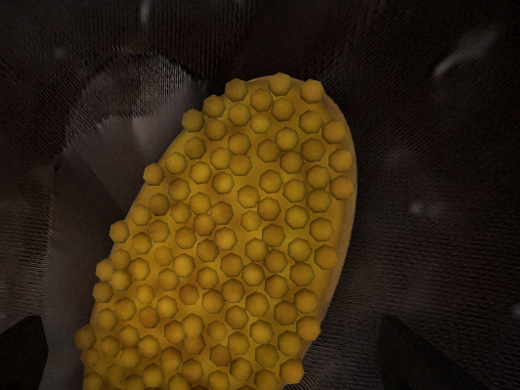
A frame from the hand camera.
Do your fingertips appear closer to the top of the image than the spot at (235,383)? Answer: yes
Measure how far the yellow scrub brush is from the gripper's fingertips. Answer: approx. 2.1 cm
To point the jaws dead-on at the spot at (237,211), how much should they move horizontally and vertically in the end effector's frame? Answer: right by 0.7 cm / up by 2.9 cm
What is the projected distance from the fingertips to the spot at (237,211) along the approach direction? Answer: approx. 1.4 cm
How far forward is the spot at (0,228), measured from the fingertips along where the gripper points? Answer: approx. 5.1 cm
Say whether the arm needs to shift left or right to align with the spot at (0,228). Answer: left
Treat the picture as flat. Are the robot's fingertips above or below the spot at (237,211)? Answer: below
